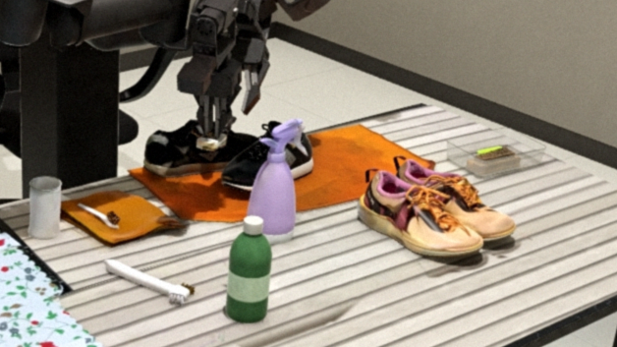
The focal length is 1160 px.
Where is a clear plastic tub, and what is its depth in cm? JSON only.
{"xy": [455, 147], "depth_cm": 232.4}
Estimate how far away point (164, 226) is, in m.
1.986
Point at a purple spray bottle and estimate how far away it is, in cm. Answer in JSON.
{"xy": [274, 183], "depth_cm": 194.6}
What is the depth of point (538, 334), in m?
1.773
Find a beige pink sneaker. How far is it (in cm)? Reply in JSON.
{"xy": [443, 232], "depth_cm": 195.6}
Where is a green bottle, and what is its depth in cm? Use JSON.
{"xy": [244, 283], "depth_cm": 171.5}
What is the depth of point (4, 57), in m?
3.445
